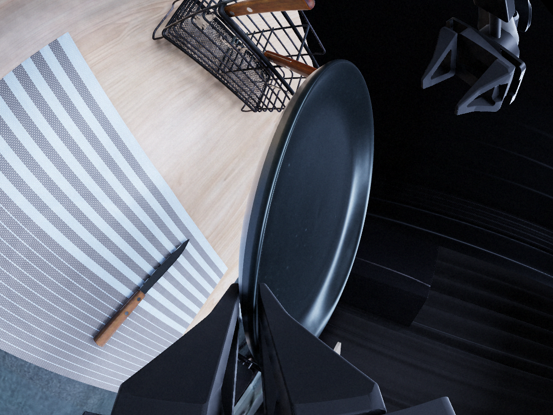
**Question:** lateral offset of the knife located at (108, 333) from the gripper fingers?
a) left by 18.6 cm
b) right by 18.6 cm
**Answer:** a

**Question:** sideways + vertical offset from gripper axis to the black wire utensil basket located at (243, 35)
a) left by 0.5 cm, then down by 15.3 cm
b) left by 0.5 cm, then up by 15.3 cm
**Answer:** b

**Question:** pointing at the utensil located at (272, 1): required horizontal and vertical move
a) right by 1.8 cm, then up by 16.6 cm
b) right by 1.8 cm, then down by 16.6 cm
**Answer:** a

